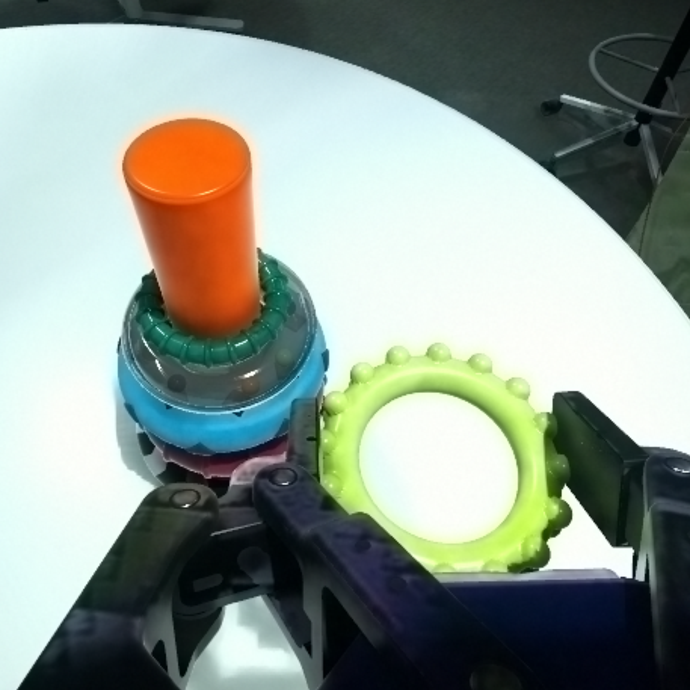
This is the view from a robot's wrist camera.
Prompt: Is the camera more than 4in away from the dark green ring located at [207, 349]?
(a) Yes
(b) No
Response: (a)

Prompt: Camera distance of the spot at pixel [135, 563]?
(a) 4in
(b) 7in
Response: (a)

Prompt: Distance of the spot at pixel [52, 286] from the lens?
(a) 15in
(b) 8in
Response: (a)

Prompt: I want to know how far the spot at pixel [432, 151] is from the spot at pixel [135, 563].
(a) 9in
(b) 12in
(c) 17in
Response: (c)

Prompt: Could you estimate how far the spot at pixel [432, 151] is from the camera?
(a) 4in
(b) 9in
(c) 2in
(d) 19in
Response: (d)

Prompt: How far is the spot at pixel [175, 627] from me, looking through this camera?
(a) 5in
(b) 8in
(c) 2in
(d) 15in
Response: (a)

